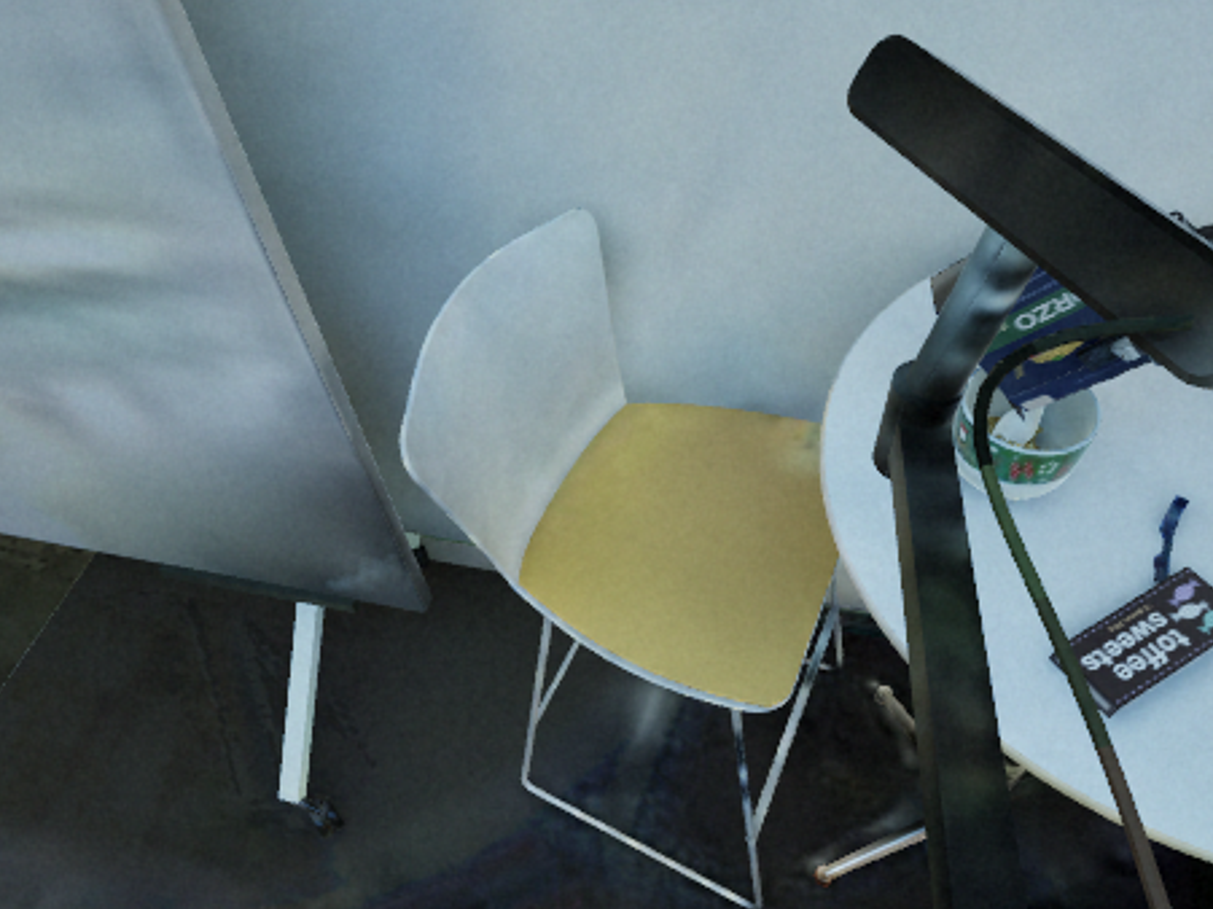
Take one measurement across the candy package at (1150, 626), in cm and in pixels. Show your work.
True size ~ 6.8 cm
Edges: (1132, 599), (1180, 672)
Size in pixels = sqrt((1180 - 1132)**2 + (672 - 599)**2) = 87 px
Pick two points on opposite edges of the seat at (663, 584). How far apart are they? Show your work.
True size ~ 94.3 cm
Edges: (532, 229), (756, 836)
Size in pixels = sqrt((756 - 532)**2 + (836 - 229)**2) = 647 px
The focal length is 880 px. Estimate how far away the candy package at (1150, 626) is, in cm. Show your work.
Distance = focal length * true size / size in pixels = 880 * 6.8 / 87 = 68.8 cm
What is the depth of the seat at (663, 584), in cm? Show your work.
Distance = focal length * true size / size in pixels = 880 * 94.3 / 647 = 128.3 cm
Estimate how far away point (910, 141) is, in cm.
31.1
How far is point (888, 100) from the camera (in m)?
0.32
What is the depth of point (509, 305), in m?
1.12
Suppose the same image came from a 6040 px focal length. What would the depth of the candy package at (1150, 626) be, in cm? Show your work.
Distance = focal length * true size / size in pixels = 6040 * 6.8 / 87 = 472.1 cm
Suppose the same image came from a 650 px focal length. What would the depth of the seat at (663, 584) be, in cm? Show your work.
Distance = focal length * true size / size in pixels = 650 * 94.3 / 647 = 94.7 cm
